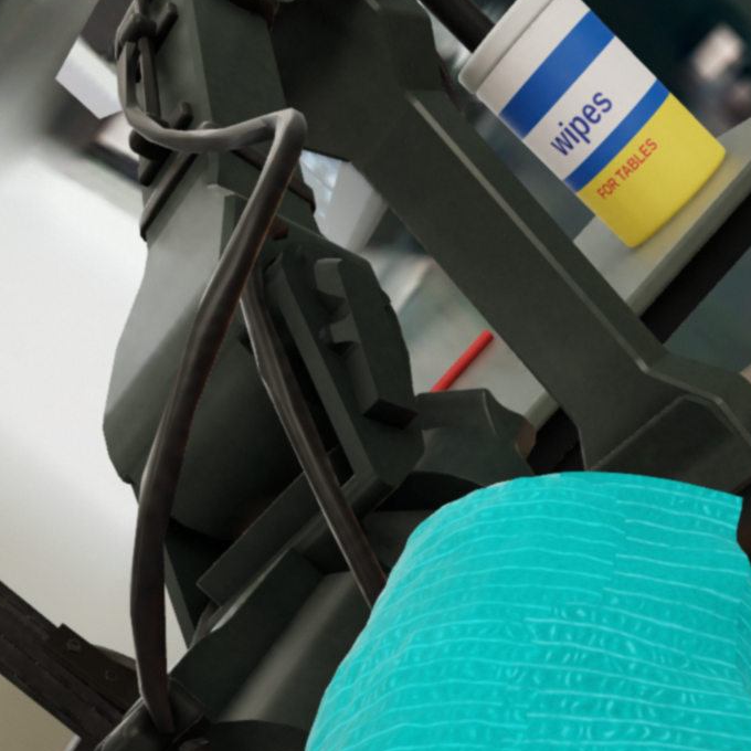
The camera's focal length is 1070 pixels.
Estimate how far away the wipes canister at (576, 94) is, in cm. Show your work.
True size ≈ 22.0 cm
Edge pixels: (500, 18), (685, 204)
Size in pixels = sqrt((685 - 500)^2 + (204 - 18)^2) = 262 px
Distance = focal length * true size / size in pixels = 1070 * 22.0 / 262 = 89.8 cm
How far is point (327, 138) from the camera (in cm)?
44.1
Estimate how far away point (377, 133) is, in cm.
43.3
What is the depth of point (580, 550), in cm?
9.6
